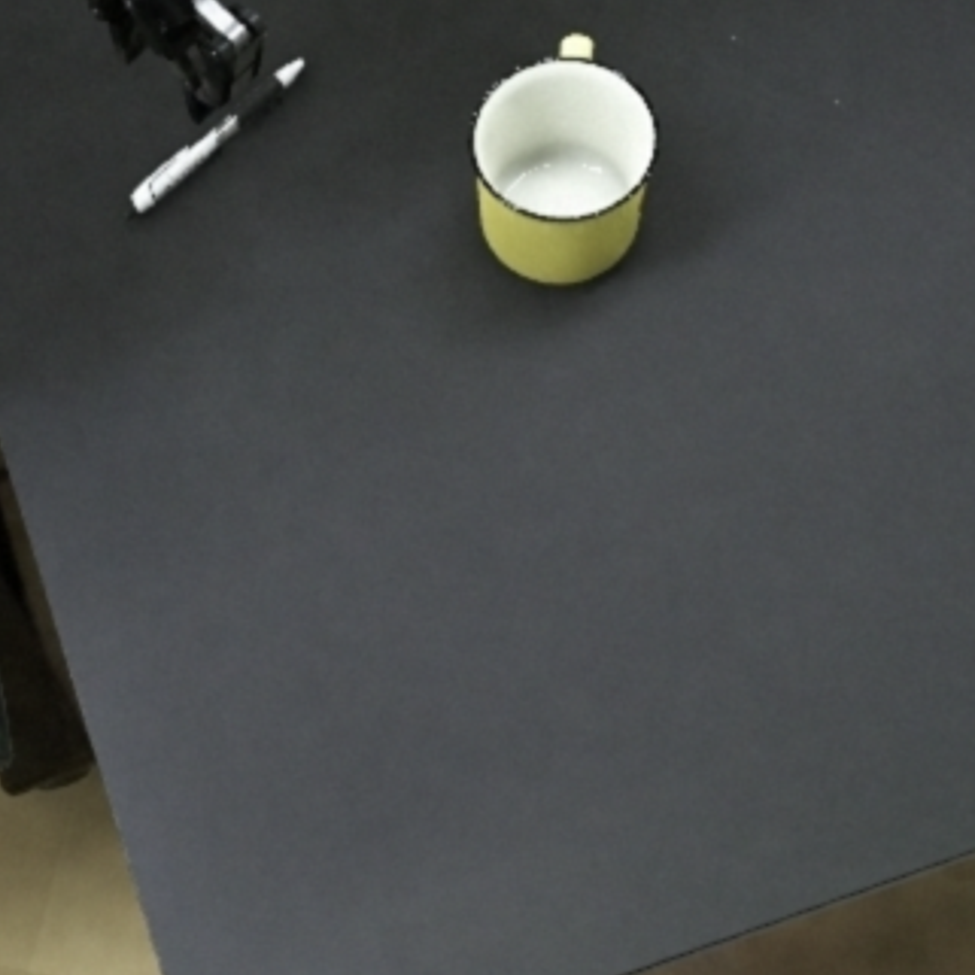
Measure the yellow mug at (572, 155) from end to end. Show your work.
True span ≈ 11.1 cm
Edges: (489, 239), (640, 88)
Span in pixels = √((640 − 489)² + (239 − 88)²) = 214 px
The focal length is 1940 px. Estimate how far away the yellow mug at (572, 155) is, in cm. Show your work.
Depth = focal length × true span / span in pixels = 1940 × 11.1 / 214 = 100.6 cm
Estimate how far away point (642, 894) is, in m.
0.943
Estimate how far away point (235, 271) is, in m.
1.081
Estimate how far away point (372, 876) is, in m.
0.959
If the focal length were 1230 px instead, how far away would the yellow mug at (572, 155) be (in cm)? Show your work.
Depth = focal length × true span / span in pixels = 1230 × 11.1 / 214 = 63.8 cm
